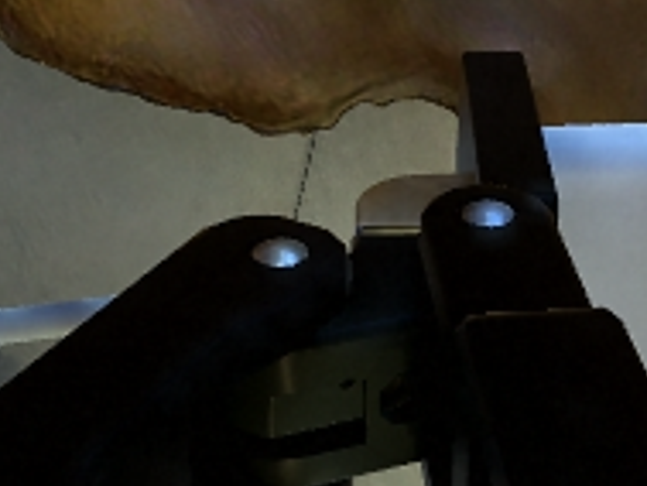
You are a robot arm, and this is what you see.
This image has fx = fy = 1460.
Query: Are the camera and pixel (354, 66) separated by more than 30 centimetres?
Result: No.
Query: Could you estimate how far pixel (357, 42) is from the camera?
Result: 21.9 centimetres.
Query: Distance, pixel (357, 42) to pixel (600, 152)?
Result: 6.3 centimetres.
